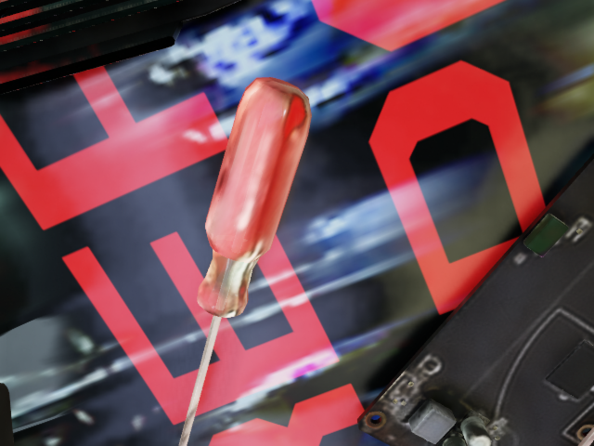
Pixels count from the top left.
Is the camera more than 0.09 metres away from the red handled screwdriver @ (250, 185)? Yes.
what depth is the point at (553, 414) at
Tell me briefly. Around 0.172 metres.
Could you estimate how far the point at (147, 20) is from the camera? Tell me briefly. The camera is 0.128 metres from the point at (147, 20).
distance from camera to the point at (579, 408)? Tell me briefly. Approximately 0.171 metres.
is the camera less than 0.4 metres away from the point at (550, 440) Yes.
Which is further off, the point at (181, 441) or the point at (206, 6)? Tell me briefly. That would be the point at (181, 441).
